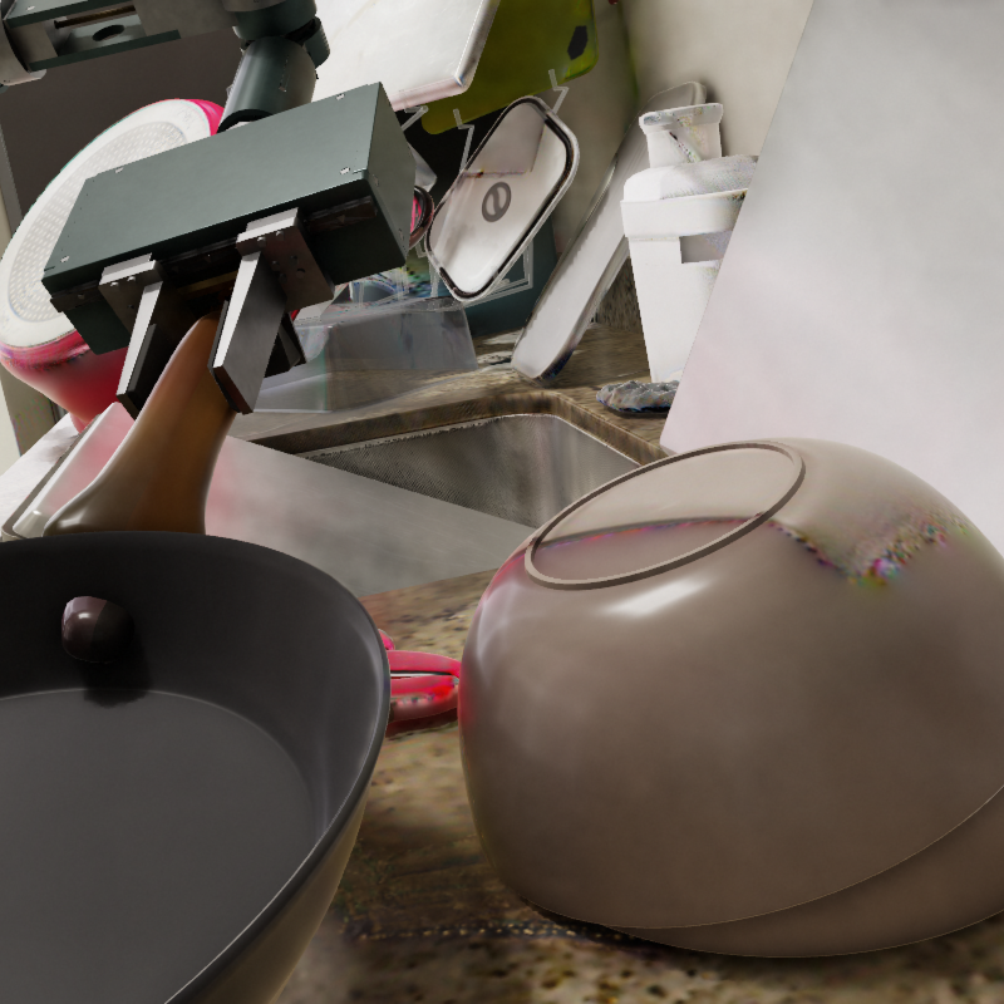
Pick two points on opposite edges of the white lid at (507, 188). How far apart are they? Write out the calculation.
True span: about 17.6 cm
Endpoints: (443, 280), (558, 117)
Apparent span = sqrt((558 - 443)^2 + (280 - 117)^2) = 199 px
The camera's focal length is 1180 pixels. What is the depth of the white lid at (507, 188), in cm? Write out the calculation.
Depth = focal length * true span / apparent span = 1180 * 17.6 / 199 = 104.4 cm
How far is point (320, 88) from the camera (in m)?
1.095
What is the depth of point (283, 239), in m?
0.468
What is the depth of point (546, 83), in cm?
106.7
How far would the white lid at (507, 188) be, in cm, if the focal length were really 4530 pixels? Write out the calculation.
Depth = focal length * true span / apparent span = 4530 * 17.6 / 199 = 400.6 cm
